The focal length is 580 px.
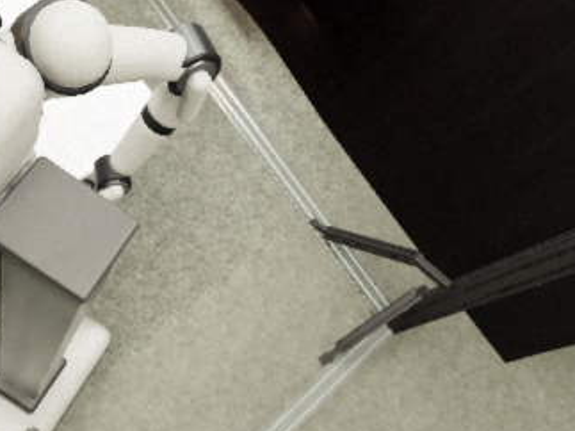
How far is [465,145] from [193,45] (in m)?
1.45

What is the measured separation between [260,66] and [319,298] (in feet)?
3.15

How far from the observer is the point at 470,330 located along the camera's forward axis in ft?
7.75

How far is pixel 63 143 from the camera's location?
121.8 cm

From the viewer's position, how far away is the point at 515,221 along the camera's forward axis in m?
2.11

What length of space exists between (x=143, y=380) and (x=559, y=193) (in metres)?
1.39

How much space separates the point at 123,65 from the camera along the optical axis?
0.76 m

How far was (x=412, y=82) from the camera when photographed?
213.7 cm

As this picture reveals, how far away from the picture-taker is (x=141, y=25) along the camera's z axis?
224.6 centimetres

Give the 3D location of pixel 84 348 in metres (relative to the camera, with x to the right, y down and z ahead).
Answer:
(-0.554, 0.362, 1.491)

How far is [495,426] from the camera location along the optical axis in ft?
7.34

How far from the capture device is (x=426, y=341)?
2.25m

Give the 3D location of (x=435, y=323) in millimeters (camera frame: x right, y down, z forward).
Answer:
(533, 417, 2301)

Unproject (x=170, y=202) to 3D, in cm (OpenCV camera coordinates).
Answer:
(-41.6, -4.2, 200.2)

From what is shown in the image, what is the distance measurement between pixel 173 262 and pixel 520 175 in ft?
3.67

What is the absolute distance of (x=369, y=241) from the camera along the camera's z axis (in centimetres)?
208.0
